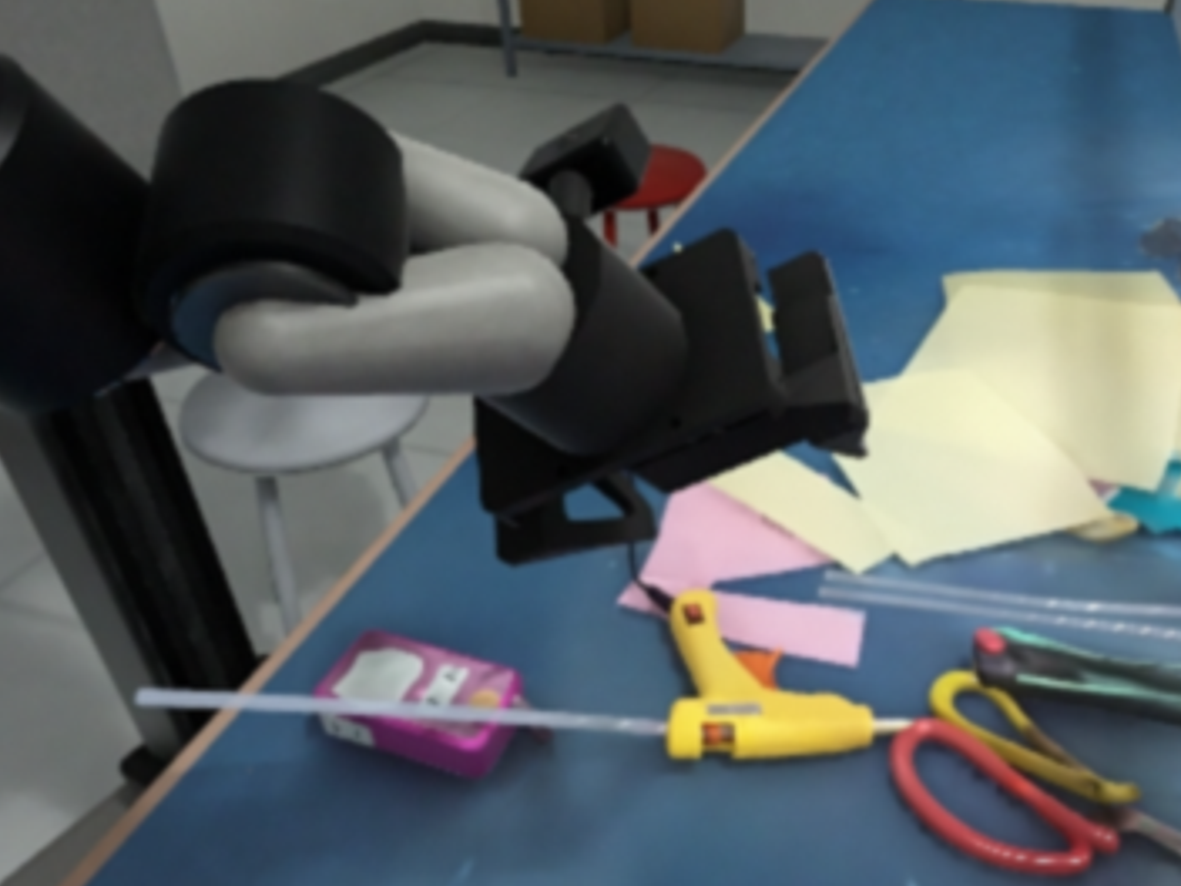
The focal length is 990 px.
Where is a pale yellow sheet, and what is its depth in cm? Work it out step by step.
Position in the image: (1088, 404)
Edge pixels: (916, 351), (1180, 399)
Size in pixels = √((1180 - 916)² + (399 - 351)²) = 268 px
Physical size ≈ 21.1 cm
Distance from the camera = focal length × physical size / size in pixels = 990 × 21.1 / 268 = 77.9 cm
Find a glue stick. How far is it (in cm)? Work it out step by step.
Position in the image: (364, 706)
Edge pixels: (137, 695), (667, 726)
Size in pixels = √((667 - 137)² + (726 - 695)²) = 531 px
Physical size ≈ 24.5 cm
Distance from the camera = focal length × physical size / size in pixels = 990 × 24.5 / 531 = 45.7 cm
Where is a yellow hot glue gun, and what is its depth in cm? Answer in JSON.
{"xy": [692, 619], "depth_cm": 56.2}
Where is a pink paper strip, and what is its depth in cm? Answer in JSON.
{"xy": [793, 635], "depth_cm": 58.6}
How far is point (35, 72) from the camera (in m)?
0.604
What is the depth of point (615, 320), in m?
0.266
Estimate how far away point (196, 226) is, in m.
0.204
